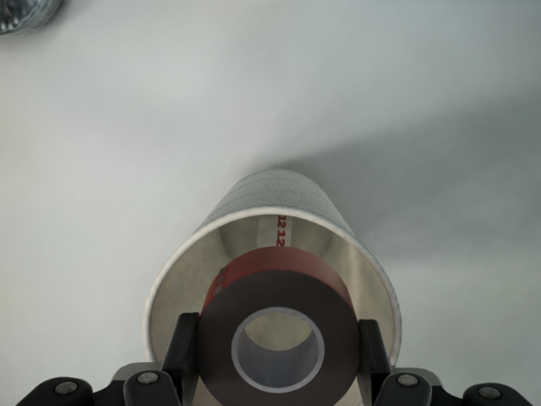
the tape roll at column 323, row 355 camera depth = 19.3 cm
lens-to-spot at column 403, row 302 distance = 35.2 cm
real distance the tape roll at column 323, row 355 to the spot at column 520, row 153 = 19.5 cm
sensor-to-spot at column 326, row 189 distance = 33.7 cm
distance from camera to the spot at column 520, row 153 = 33.0 cm
